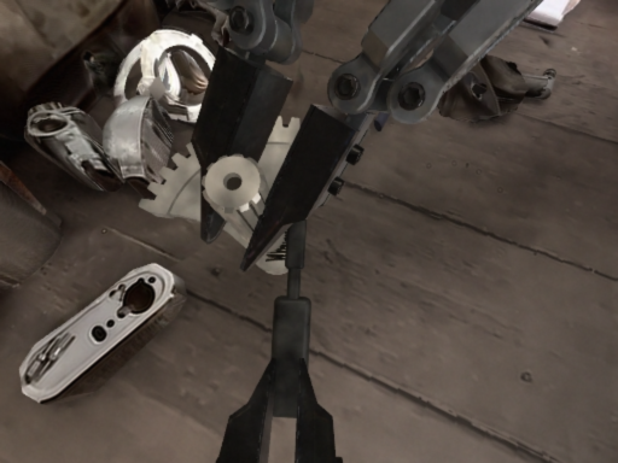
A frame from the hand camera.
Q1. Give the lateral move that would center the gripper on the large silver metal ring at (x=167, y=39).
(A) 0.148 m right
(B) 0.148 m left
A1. (B) 0.148 m left

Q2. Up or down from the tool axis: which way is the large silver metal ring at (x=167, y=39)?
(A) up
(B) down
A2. (A) up

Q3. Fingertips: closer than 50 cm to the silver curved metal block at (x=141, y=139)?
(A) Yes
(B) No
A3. (A) Yes

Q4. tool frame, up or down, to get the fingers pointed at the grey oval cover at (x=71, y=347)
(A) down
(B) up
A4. (A) down

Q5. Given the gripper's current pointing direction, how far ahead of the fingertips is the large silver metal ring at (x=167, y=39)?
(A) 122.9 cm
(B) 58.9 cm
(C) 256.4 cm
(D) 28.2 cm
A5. (D) 28.2 cm

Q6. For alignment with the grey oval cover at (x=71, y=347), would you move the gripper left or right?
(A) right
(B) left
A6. (B) left

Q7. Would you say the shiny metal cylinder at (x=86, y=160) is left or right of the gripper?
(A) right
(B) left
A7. (B) left

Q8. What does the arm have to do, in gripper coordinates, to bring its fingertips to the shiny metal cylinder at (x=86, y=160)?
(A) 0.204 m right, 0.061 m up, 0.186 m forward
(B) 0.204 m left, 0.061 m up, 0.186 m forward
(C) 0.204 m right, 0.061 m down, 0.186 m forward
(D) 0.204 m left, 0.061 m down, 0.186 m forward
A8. (B) 0.204 m left, 0.061 m up, 0.186 m forward

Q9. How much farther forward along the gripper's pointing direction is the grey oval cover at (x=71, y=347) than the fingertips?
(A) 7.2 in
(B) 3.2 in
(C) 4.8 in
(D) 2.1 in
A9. (B) 3.2 in

